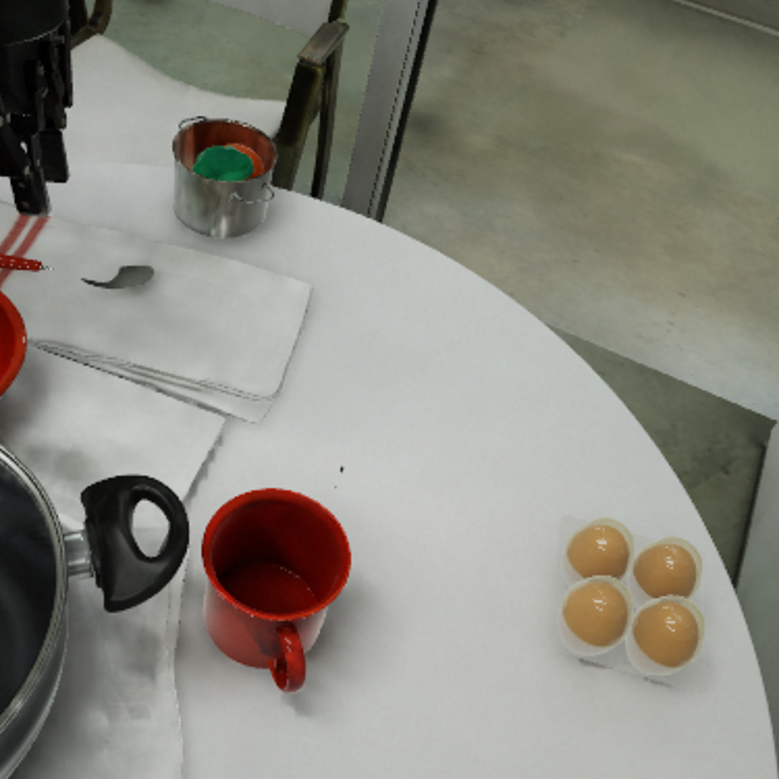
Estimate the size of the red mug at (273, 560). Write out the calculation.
Real span ≈ 11.2 cm
Edge pixels: (233, 660), (301, 493)
Apparent span = √((301 - 233)² + (660 - 493)²) = 180 px
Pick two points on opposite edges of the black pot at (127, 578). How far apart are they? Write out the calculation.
Real span ≈ 6.5 cm
Edge pixels: (92, 577), (167, 486)
Apparent span = √((167 - 92)² + (577 - 486)²) = 118 px
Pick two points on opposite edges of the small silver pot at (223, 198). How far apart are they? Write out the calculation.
Real span ≈ 11.4 cm
Edge pixels: (216, 238), (228, 118)
Apparent span = √((228 - 216)² + (238 - 118)²) = 121 px
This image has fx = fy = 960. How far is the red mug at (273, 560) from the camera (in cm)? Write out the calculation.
Depth = focal length · real span / apparent span = 960 · 11.2 / 180 = 59.7 cm
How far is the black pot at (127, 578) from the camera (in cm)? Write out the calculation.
Depth = focal length · real span / apparent span = 960 · 6.5 / 118 = 52.9 cm
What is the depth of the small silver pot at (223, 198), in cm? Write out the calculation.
Depth = focal length · real span / apparent span = 960 · 11.4 / 121 = 90.4 cm
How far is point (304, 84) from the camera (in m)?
1.385
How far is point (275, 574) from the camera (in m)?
0.658
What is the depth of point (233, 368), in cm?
76.5
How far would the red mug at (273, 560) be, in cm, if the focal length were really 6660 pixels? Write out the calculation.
Depth = focal length · real span / apparent span = 6660 · 11.2 / 180 = 414.4 cm
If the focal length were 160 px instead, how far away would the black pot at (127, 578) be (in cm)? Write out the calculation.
Depth = focal length · real span / apparent span = 160 · 6.5 / 118 = 8.8 cm
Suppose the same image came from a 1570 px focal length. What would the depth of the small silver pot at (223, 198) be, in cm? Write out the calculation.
Depth = focal length · real span / apparent span = 1570 · 11.4 / 121 = 147.9 cm
